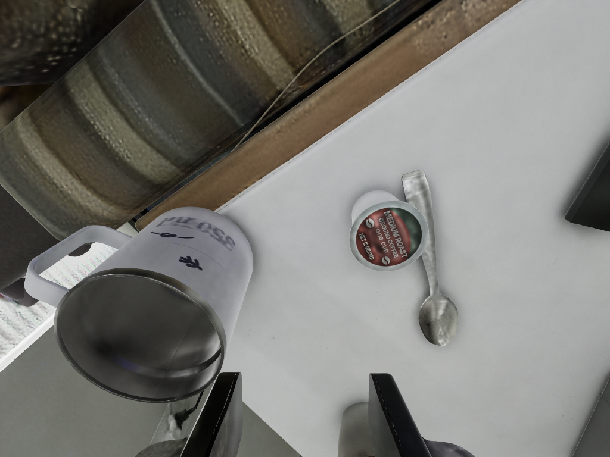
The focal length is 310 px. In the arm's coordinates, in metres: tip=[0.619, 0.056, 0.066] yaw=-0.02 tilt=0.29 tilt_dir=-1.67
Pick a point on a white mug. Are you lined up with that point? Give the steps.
White mug: at (191, 264)
Spot straight below the gripper: (309, 223)
Offset right in the image ≈ -0.063 m
Offset up in the image ≈ 0.007 m (measured parallel to the ground, though from here the point appears below the landing spot)
Image right, in the arm's axes = (cos(yaw), sin(yaw)) = (cos(-0.02), sin(-0.02)) = (1.000, -0.020)
Image up, in the arm's axes = (-sin(yaw), cos(yaw)) = (0.020, 1.000)
Move = offset right × image right + offset up × image up = -0.063 × (1.000, -0.020) + 0.007 × (0.020, 1.000) = (-0.063, 0.008) m
Target = tip + move = (0.619, 0.056) + (-0.063, 0.008) = (0.556, 0.064) m
Distance to move = √((-0.063)² + 0.008²) = 0.064 m
Lined up (within 0.02 m)? 0.064 ≥ 0.02, so no
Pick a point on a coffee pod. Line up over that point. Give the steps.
Coffee pod: at (378, 227)
Spot straight below the gripper: (309, 223)
Offset right in the image ≈ 0.044 m
Offset up in the image ≈ 0.016 m
Image right, in the arm's axes = (cos(yaw), sin(yaw)) = (cos(-0.02), sin(-0.02)) = (1.000, -0.020)
Image up, in the arm's axes = (-sin(yaw), cos(yaw)) = (0.020, 1.000)
Move = offset right × image right + offset up × image up = 0.044 × (1.000, -0.020) + 0.016 × (0.020, 1.000) = (0.044, 0.015) m
Target = tip + move = (0.619, 0.056) + (0.044, 0.015) = (0.663, 0.071) m
Distance to move = √(0.044² + 0.015²) = 0.046 m
Lined up before moving (within 0.02 m)? 0.046 ≥ 0.02, so no
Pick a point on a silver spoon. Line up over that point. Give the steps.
Silver spoon: at (442, 328)
Spot straight below the gripper: (309, 223)
Offset right in the image ≈ 0.118 m
Offset up in the image ≈ -0.099 m
Image right, in the arm's axes = (cos(yaw), sin(yaw)) = (cos(-0.02), sin(-0.02)) = (1.000, -0.020)
Image up, in the arm's axes = (-sin(yaw), cos(yaw)) = (0.020, 1.000)
Move = offset right × image right + offset up × image up = 0.118 × (1.000, -0.020) + (-0.099) × (0.020, 1.000) = (0.116, -0.101) m
Target = tip + move = (0.619, 0.056) + (0.116, -0.101) = (0.735, -0.045) m
Distance to move = √(0.116² + (-0.101)²) = 0.154 m
Lined up before moving (within 0.02 m)? 0.154 ≥ 0.02, so no
